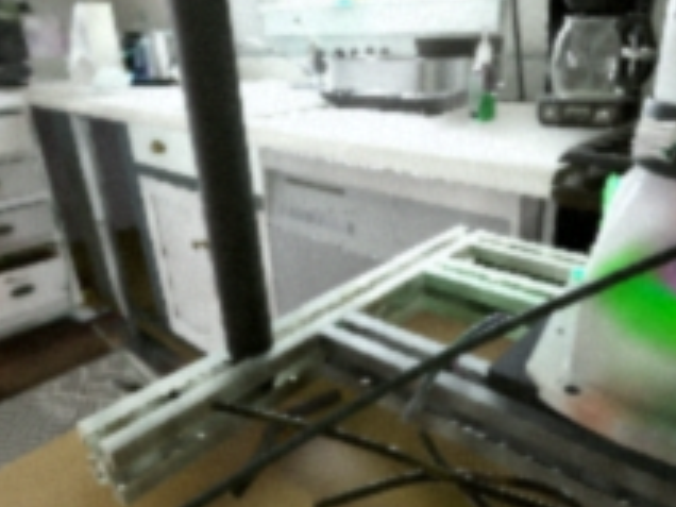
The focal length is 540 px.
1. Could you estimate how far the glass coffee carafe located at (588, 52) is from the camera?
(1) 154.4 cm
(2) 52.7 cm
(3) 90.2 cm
(3)
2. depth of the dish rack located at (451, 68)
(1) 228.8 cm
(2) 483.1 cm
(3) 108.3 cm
(3)
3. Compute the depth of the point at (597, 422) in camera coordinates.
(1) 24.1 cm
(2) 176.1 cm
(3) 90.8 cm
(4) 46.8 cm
(1)
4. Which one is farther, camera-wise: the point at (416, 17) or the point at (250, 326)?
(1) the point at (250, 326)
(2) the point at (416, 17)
(2)
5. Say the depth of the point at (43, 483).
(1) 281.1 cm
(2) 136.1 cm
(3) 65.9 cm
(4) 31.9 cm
(4)
